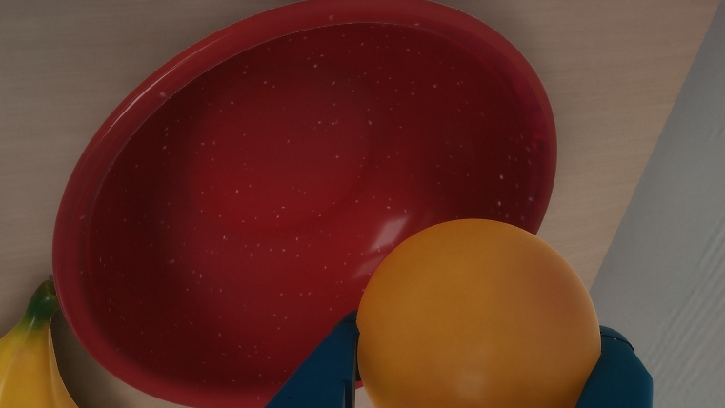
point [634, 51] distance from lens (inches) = 11
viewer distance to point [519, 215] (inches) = 9
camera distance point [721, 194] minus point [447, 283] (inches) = 8
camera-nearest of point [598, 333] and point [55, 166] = point [598, 333]
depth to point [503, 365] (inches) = 5
